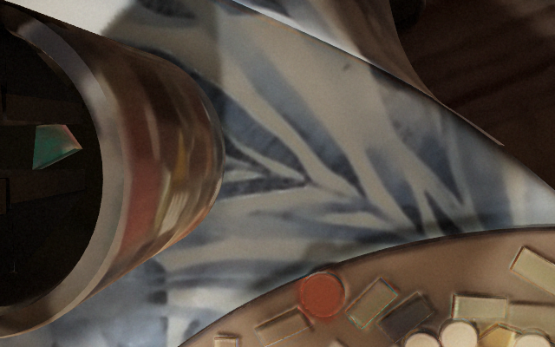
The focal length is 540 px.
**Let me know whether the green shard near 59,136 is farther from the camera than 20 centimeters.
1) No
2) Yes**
1

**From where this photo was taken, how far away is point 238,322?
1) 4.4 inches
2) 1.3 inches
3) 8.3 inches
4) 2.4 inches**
3

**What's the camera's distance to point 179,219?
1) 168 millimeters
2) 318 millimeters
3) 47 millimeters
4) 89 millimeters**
1

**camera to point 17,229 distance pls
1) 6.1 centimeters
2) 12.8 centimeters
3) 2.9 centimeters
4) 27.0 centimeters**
2

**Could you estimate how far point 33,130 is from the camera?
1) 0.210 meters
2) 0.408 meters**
1

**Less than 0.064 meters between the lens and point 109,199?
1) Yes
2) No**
2

